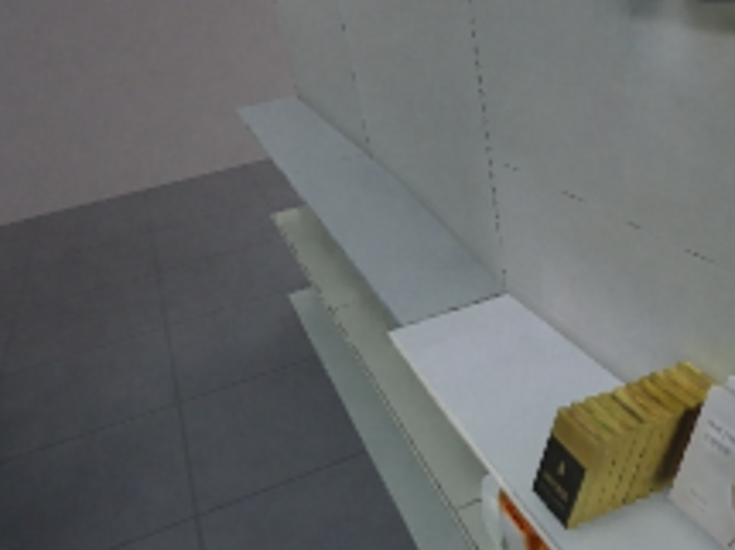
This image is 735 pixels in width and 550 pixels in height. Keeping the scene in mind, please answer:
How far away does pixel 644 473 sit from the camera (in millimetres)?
870

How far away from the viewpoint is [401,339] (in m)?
1.393

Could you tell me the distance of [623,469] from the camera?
85.8cm

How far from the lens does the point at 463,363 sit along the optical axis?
1274 mm

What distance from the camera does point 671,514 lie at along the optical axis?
85.6 centimetres

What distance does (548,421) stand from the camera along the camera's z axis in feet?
3.534

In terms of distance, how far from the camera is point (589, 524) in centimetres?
87.4

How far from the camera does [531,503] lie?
0.931 m
